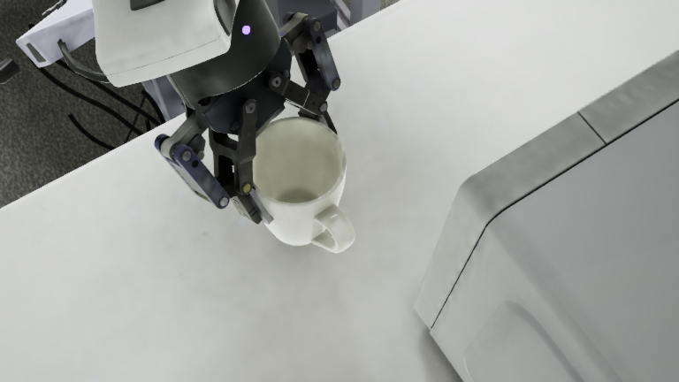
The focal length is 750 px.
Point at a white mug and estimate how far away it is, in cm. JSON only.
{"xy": [286, 156], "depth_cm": 57.0}
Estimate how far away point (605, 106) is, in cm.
40.2
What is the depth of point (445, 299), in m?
0.51
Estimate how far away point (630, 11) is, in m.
0.75
